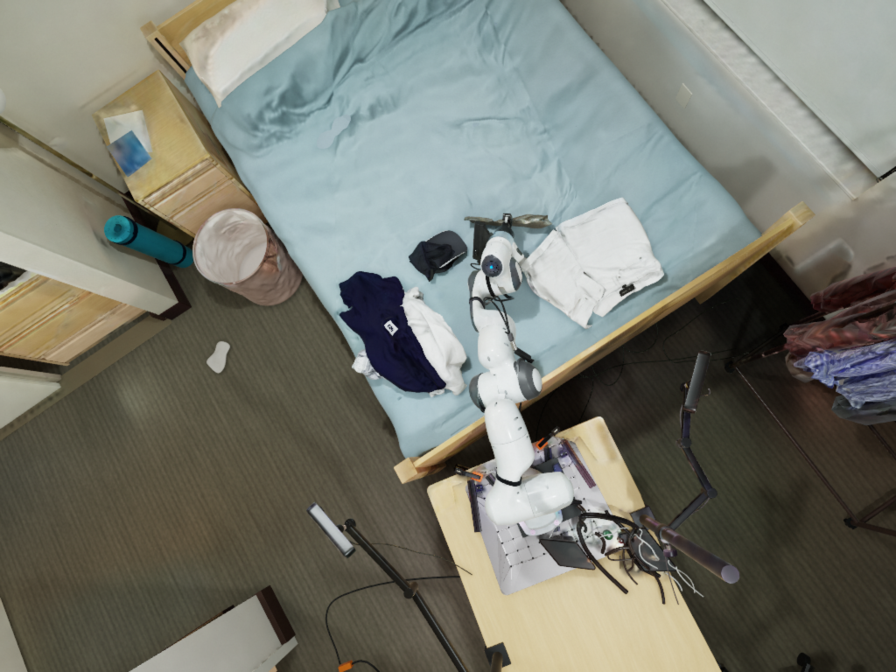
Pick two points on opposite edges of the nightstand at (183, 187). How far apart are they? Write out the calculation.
Real span ≈ 34.6 cm
Edge pixels: (154, 207), (216, 167)
Span in pixels = sqrt((216 - 154)^2 + (207 - 167)^2) = 74 px
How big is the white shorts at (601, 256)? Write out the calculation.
Real span ≈ 44.6 cm
Edge pixels: (542, 298), (643, 228)
Span in pixels = sqrt((643 - 542)^2 + (298 - 228)^2) = 123 px
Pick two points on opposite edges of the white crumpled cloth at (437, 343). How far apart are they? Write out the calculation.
Real span ≈ 34.4 cm
Edge pixels: (425, 304), (454, 395)
Span in pixels = sqrt((454 - 425)^2 + (395 - 304)^2) = 96 px
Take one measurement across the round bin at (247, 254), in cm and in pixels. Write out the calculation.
Real span ≈ 57.1 cm
Edge pixels: (197, 230), (300, 281)
Span in pixels = sqrt((300 - 197)^2 + (281 - 230)^2) = 115 px
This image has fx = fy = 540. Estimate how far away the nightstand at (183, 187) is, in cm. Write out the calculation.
Depth = focal length * real span / span in pixels = 540 * 34.6 / 74 = 252.5 cm
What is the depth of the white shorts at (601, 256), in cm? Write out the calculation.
Depth = focal length * real span / span in pixels = 540 * 44.6 / 123 = 195.8 cm
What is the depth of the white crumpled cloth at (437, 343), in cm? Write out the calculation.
Depth = focal length * real span / span in pixels = 540 * 34.4 / 96 = 193.5 cm
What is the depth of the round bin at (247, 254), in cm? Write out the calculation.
Depth = focal length * real span / span in pixels = 540 * 57.1 / 115 = 268.1 cm
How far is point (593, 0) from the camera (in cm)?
269.7
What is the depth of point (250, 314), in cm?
302.4
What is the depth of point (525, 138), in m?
2.14
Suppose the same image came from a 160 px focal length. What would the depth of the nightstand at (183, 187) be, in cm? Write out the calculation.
Depth = focal length * real span / span in pixels = 160 * 34.6 / 74 = 74.8 cm
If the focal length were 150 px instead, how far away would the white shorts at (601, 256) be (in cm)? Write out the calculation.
Depth = focal length * real span / span in pixels = 150 * 44.6 / 123 = 54.4 cm
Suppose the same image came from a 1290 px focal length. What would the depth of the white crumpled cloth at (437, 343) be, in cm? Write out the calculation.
Depth = focal length * real span / span in pixels = 1290 * 34.4 / 96 = 462.2 cm
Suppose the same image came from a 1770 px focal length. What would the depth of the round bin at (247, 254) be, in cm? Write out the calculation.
Depth = focal length * real span / span in pixels = 1770 * 57.1 / 115 = 878.8 cm
